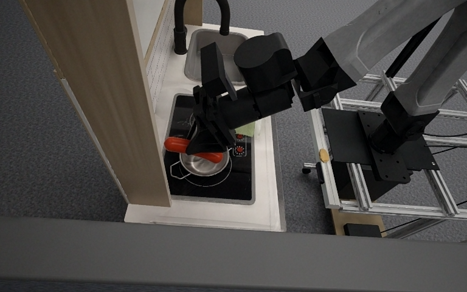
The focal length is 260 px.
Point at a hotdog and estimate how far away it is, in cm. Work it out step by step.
Location: (172, 143)
Opposite edges: (164, 142), (186, 146)
Apparent size = √((186 - 164)² + (146 - 142)²) = 22 px
Actual size ≈ 3.9 cm
Depth = focal length · actual size / apparent size = 260 · 3.9 / 22 = 46.1 cm
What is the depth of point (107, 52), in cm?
20.7
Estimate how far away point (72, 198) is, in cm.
110.2
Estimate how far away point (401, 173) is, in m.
0.561
